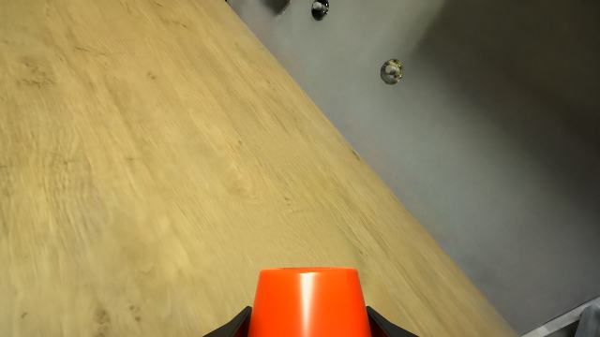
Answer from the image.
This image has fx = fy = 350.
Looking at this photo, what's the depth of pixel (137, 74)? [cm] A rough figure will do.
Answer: Maybe 57cm.
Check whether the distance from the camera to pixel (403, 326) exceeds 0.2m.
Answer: Yes.
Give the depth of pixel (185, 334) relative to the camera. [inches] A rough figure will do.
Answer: Approximately 13in.
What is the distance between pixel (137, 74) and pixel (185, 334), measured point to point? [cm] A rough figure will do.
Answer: 42cm or so.
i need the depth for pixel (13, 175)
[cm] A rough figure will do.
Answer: The camera is 35cm from pixel (13, 175).
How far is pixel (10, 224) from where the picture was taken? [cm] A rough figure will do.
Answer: 32cm from the camera.
